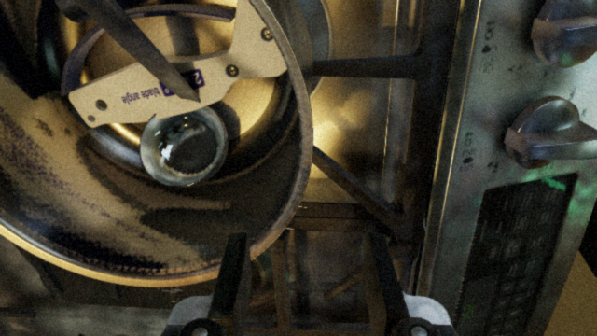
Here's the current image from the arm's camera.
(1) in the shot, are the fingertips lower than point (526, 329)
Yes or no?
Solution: No.
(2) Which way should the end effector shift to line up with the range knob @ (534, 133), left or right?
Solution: Right for the range knob @ (534, 133).
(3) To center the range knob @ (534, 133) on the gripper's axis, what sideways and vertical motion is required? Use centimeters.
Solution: It's 14.8 cm to the right and 1.6 cm down.
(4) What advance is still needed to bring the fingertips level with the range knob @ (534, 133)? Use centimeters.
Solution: It's 12.7 cm.
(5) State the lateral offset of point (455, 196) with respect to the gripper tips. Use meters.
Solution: Around 0.110 m to the right.
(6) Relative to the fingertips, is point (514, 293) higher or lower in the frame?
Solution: In the frame, point (514, 293) appears lower than the fingertips.
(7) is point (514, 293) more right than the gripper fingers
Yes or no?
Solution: yes
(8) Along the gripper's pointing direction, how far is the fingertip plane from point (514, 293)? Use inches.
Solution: 6.4 in from the fingertips.
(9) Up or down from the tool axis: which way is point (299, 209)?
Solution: For pointing at point (299, 209), the required vertical shift in the gripper frame is down.
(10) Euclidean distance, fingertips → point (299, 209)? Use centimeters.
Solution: Roughly 19.3 cm.
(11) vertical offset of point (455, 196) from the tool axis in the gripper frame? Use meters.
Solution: For the arm to point straight at point (455, 196), its up/down shift in the gripper's frame is 0.070 m down.
